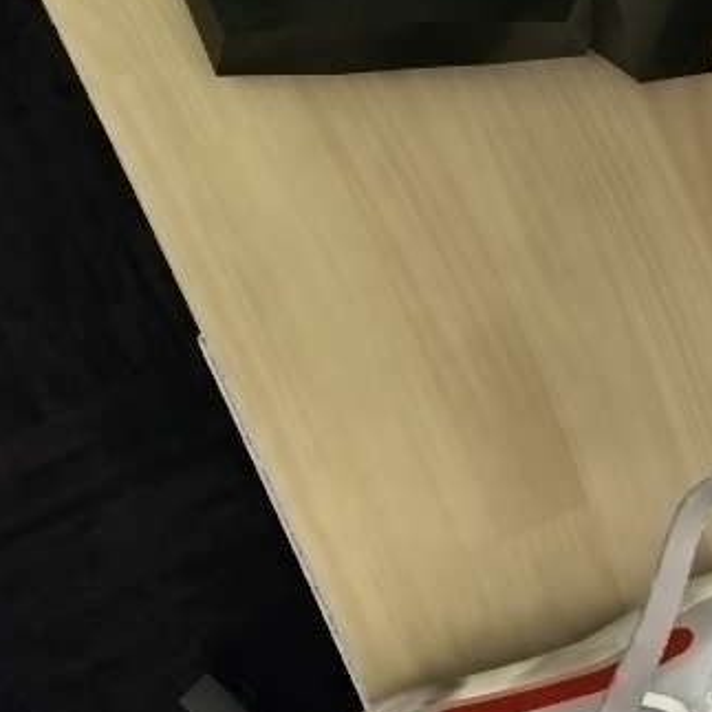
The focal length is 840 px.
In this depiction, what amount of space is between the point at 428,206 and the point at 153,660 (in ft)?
3.371

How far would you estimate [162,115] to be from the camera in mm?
298

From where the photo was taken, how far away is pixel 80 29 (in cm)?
29.5

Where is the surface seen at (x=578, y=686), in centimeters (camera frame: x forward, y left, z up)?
(26.6, -8.0, -11.0)

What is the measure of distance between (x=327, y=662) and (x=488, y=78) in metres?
1.021

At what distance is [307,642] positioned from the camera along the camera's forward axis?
1.160 metres

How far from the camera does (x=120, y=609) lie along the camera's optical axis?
1.139m

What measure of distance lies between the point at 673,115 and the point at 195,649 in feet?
3.442

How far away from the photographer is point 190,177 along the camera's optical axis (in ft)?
0.979

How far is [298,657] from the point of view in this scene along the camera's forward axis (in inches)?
45.63

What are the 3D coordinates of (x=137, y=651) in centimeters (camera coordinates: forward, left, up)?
(114.1, 31.7, -43.2)

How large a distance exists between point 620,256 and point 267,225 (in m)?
0.133

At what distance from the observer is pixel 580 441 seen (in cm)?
30.9

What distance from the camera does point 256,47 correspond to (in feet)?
0.933

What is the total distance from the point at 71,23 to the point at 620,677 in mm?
291

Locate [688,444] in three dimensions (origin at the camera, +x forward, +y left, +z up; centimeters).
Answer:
(31.3, -13.2, -3.0)

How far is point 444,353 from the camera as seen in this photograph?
305 mm
